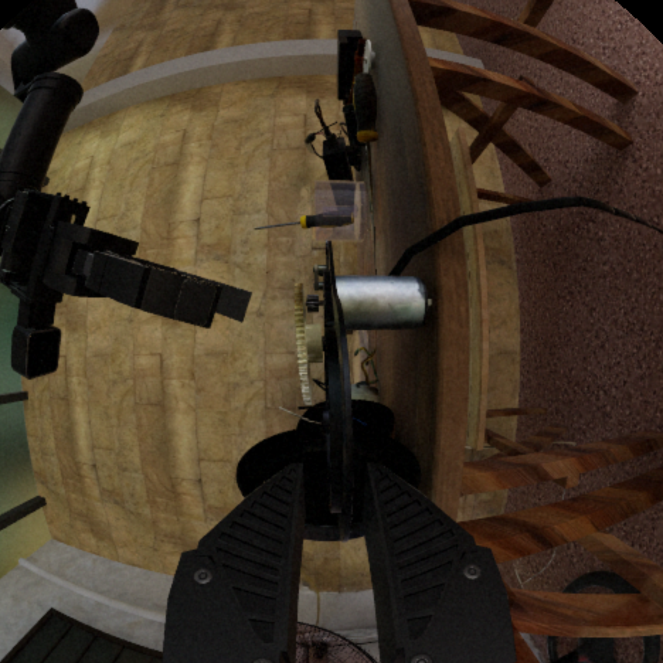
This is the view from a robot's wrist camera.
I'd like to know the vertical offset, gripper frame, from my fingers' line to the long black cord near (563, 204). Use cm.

12.0 cm up.

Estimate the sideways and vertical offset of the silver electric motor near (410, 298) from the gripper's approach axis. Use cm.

4.9 cm right, then 5.3 cm up.

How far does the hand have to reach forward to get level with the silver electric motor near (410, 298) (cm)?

10.4 cm.

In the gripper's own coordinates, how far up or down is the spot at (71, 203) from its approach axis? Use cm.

14.4 cm up.

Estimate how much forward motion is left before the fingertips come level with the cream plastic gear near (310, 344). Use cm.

7.7 cm.

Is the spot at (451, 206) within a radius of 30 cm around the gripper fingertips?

Yep.

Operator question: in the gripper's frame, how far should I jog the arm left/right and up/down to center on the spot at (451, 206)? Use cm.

7.8 cm right, then 11.4 cm up.

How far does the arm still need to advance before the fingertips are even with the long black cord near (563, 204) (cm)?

6.6 cm.

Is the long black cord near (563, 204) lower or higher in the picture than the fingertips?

Higher.

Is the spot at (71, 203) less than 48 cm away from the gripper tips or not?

Yep.

